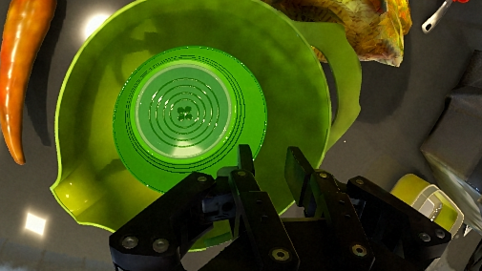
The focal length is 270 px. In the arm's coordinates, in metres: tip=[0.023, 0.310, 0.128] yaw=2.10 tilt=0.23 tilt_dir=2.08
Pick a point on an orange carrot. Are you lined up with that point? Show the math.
Orange carrot: pixel (26, 30)
Going straight down, the gripper lands at: (229, 116)
Error right in the image: about -0.166 m
Error up in the image: about 0.090 m
Image right, in the arm's axes = (cos(yaw), sin(yaw)) = (cos(2.10), sin(2.10)) = (-0.505, 0.863)
Image up, in the arm's axes = (-sin(yaw), cos(yaw)) = (-0.863, -0.505)
Move = error right * image right + error up * image up = -0.166 * (-0.505, 0.863) + 0.090 * (-0.863, -0.505) = (0.006, -0.189) m
Target = tip + move = (0.023, 0.310) + (0.006, -0.189) = (0.029, 0.121) m
Length of the move = sqrt(0.006^2 + (-0.189)^2) = 0.189 m
Lined up (within 0.02 m)? 0.189 >= 0.02, so no
